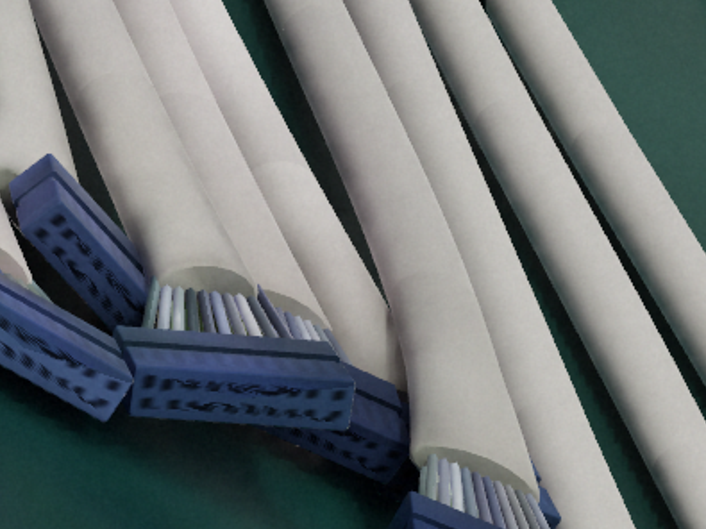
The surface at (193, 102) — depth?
Looks like 585 millimetres.
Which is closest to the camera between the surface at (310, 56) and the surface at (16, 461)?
The surface at (16, 461) is in front.
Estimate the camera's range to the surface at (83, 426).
The camera is 503 millimetres from the surface at (83, 426).
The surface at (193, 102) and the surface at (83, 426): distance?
They're about 93 millimetres apart.
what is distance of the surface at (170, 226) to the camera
527 millimetres.
